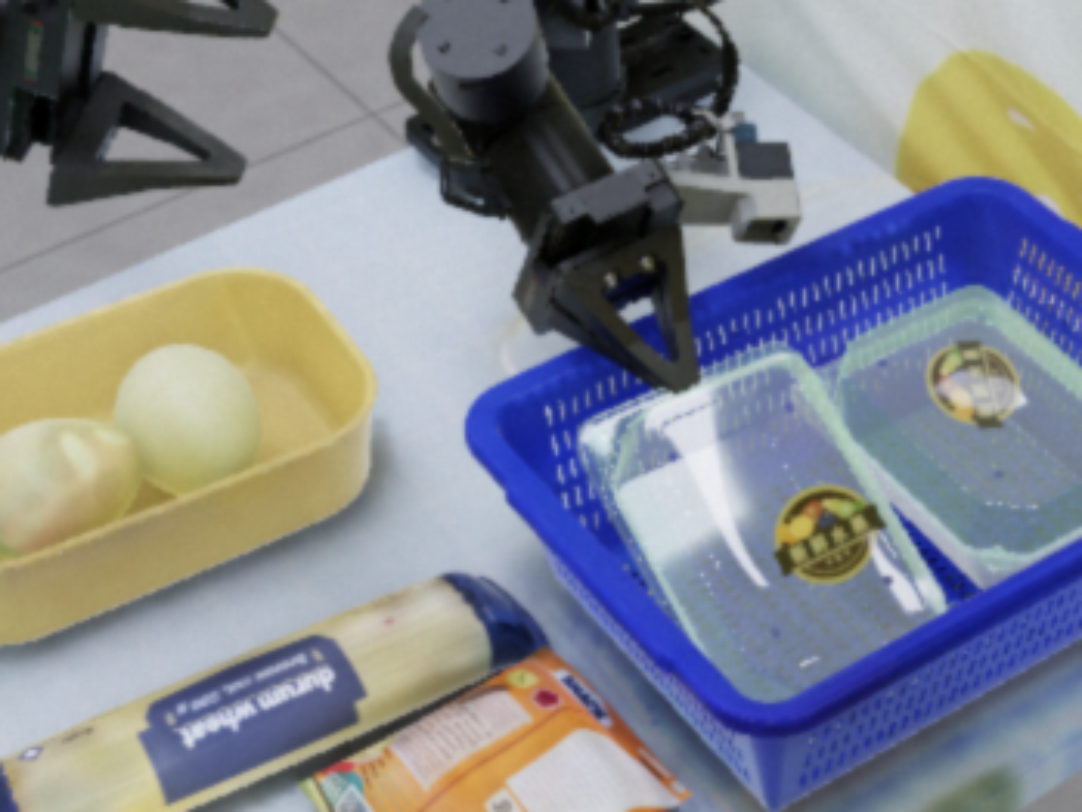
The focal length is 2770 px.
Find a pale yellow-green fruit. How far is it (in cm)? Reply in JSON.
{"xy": [184, 432], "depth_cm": 139.3}
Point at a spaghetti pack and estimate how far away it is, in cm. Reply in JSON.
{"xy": [218, 736], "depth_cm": 126.3}
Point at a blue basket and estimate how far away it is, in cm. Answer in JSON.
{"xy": [1002, 218], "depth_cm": 149.2}
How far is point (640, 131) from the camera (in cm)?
170.5
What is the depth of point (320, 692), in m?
1.286
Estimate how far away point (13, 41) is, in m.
1.124
